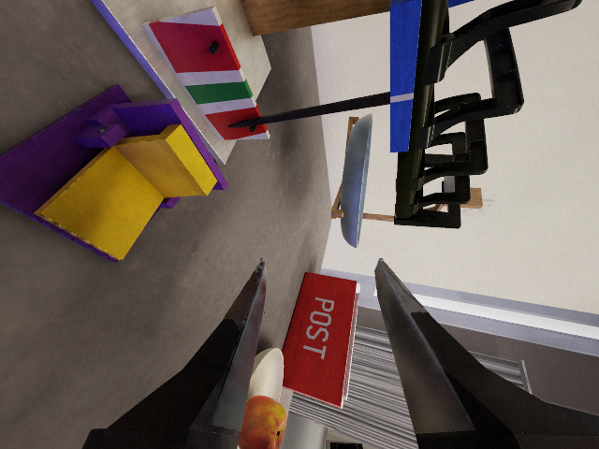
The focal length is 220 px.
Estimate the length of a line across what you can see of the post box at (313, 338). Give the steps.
Actual size ≈ 14.4 cm
Opposite edges: (285, 335), (349, 343)
Size in pixels = sqrt((349 - 285)^2 + (343 - 335)^2) = 64 px
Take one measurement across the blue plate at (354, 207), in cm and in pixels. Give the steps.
Actual size ≈ 16.3 cm
Opposite edges: (347, 243), (361, 116)
Size in pixels = sqrt((361 - 347)^2 + (243 - 116)^2) = 128 px
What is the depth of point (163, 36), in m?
0.14
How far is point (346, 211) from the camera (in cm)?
26.4
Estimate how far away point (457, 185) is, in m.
0.25
